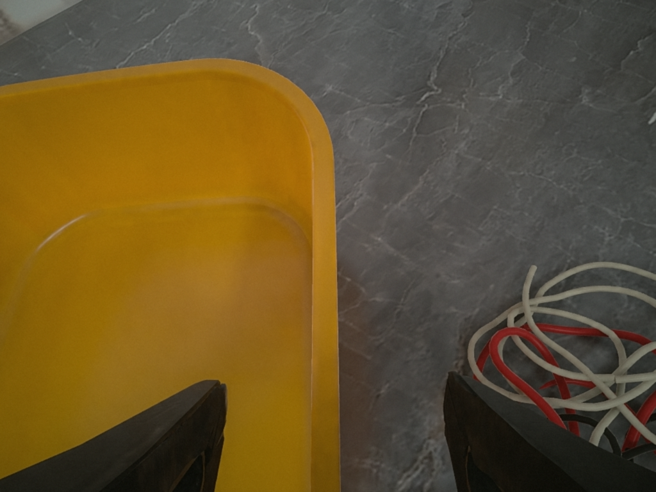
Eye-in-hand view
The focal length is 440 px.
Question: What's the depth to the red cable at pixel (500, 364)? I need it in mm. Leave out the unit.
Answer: 137

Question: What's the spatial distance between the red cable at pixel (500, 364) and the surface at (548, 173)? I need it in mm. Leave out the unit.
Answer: 91

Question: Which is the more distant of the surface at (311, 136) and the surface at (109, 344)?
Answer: surface at (109, 344)

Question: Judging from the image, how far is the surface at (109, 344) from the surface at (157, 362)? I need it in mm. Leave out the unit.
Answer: 23

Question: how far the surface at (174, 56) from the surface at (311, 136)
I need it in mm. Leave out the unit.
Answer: 179

